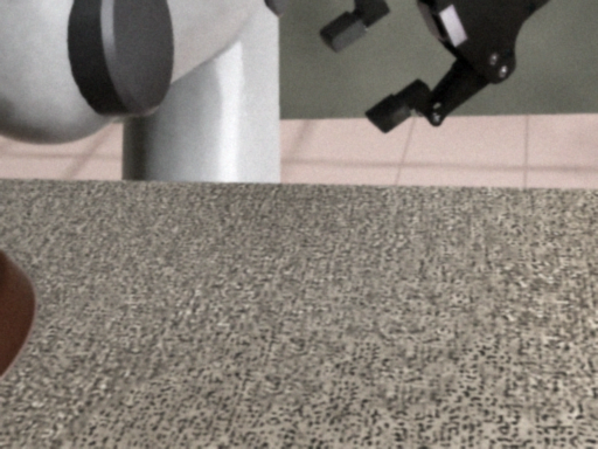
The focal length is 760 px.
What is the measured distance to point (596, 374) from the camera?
11.21 inches

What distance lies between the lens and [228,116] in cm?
73.9

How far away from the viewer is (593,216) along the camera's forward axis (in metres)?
0.36

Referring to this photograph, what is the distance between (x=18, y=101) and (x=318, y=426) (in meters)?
0.30

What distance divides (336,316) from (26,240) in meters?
0.18

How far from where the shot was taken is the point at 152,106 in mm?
506

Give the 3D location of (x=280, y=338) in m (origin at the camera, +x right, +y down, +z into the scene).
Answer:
(-0.008, 0.048, 0.322)

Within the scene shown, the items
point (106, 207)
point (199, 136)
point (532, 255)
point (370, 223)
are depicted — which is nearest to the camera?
point (532, 255)

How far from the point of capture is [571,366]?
0.949 ft

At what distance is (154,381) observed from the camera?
310 mm

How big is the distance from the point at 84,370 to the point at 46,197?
0.518 feet

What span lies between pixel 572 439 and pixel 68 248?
0.26 m

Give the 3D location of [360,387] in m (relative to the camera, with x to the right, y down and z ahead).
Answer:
(0.024, 0.063, 0.294)

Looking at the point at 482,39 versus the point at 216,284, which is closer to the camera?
the point at 216,284

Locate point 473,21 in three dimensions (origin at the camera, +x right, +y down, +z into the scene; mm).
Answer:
(88, -102, 379)

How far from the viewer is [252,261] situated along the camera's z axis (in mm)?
369

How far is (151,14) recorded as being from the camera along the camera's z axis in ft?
1.65

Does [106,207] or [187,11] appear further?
[187,11]

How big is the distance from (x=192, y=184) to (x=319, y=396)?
0.603 feet

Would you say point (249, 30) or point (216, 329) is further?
point (249, 30)

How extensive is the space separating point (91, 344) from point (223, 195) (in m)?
0.12

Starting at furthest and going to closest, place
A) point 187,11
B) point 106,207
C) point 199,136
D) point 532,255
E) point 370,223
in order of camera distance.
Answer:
point 199,136
point 187,11
point 106,207
point 370,223
point 532,255

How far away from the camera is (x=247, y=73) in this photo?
750mm
